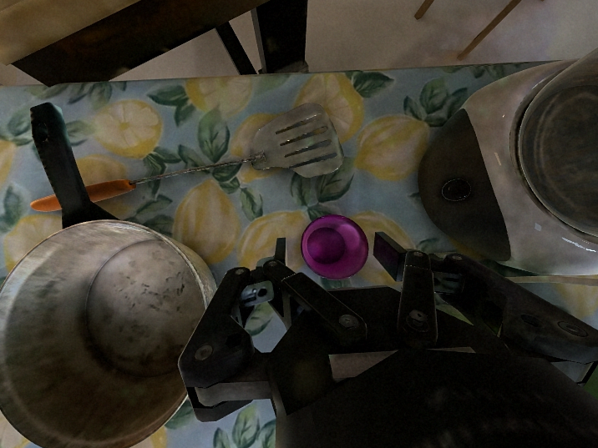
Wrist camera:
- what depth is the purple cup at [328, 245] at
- about 203 millimeters
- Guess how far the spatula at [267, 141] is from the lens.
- about 198 millimeters
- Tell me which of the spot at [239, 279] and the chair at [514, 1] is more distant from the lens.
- the chair at [514, 1]
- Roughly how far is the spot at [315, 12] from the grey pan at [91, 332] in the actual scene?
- about 1551 millimeters
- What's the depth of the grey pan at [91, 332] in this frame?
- about 190 millimeters
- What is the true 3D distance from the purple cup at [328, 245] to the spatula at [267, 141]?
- about 122 millimeters
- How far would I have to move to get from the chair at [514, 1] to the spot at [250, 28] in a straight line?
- about 1201 millimeters
